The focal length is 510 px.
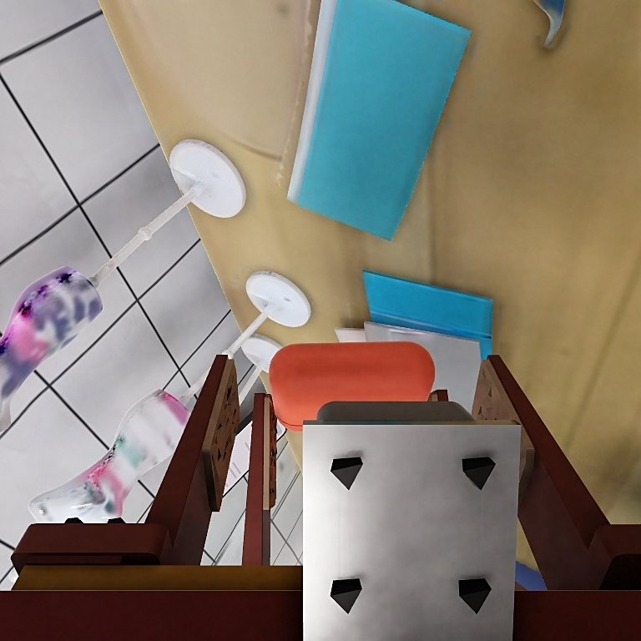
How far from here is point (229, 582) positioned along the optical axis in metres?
0.084

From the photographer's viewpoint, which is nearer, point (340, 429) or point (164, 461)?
point (340, 429)

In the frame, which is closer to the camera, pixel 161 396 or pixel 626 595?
pixel 626 595

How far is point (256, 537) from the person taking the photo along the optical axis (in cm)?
17.0

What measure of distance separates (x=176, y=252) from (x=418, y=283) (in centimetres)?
23.8

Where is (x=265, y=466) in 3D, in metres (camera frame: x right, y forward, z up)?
(-0.019, 0.177, -0.051)

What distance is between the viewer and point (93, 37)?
35.1cm

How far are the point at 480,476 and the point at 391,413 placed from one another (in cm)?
1.6

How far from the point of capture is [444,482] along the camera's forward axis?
0.208ft

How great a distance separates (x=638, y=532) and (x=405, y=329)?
0.291 m

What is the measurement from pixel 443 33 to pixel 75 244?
0.957 ft

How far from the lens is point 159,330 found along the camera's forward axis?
18.81 inches

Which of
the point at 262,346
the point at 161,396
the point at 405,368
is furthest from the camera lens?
the point at 262,346

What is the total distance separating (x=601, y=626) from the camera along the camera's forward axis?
0.074 meters

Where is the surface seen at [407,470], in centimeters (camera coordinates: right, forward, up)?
(1.1, 6.3, -1.9)

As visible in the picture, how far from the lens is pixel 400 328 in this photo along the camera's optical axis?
381mm

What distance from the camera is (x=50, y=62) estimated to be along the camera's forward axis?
33.0 centimetres
